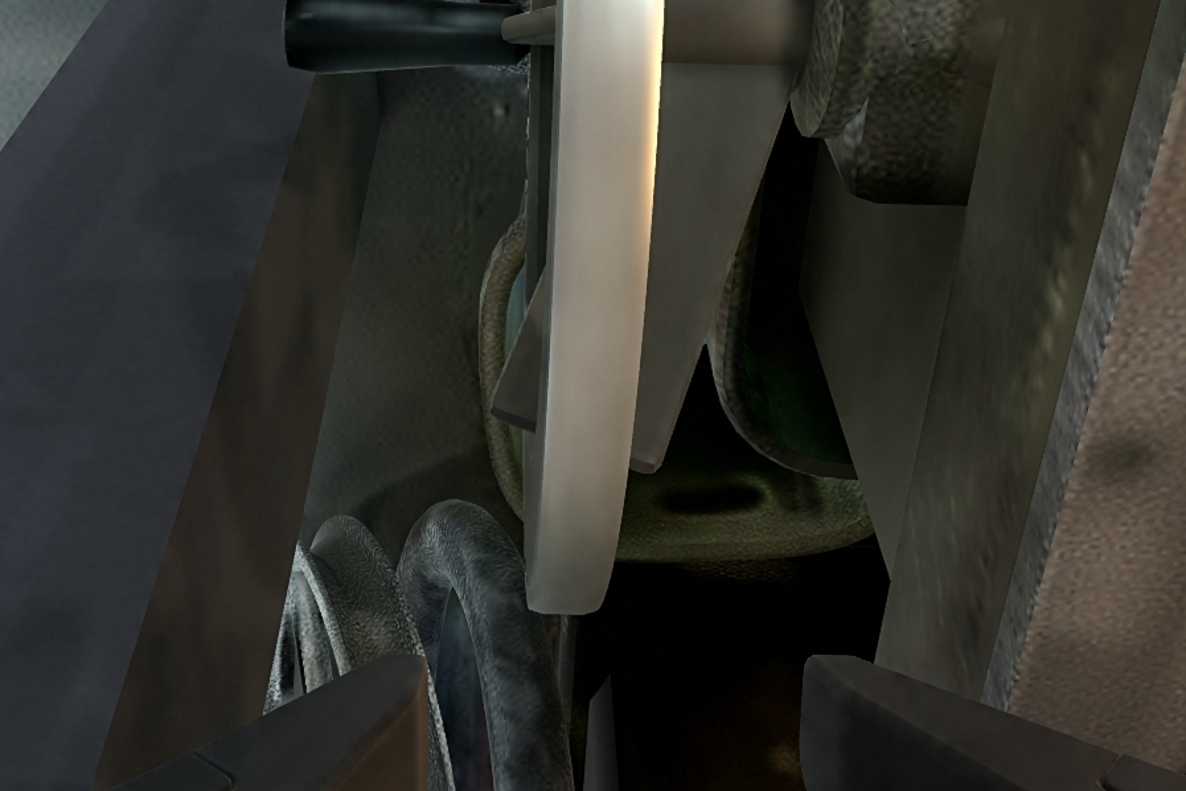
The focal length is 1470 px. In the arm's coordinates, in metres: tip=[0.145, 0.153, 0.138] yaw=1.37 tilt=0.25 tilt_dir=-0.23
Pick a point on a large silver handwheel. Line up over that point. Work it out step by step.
Large silver handwheel: pixel (639, 131)
Going straight down, the gripper lands at: (578, 202)
Offset right in the image ≈ 0.008 m
Offset up in the image ≈ 0.010 m
Image right, in the arm's axes = (cos(yaw), sin(yaw)) = (cos(1.37), sin(1.37)) = (0.199, 0.980)
Image up, in the arm's axes = (-sin(yaw), cos(yaw)) = (-0.980, 0.199)
Move = offset right × image right + offset up × image up = 0.008 × (0.199, 0.980) + 0.010 × (-0.980, 0.199) = (-0.008, 0.010) m
Target = tip + move = (0.145, 0.153) + (-0.008, 0.010) = (0.137, 0.163) m
Distance to move = √((-0.008)² + 0.010²) = 0.013 m
Lined up before moving (within 0.02 m)? 0.013 < 0.02, so yes
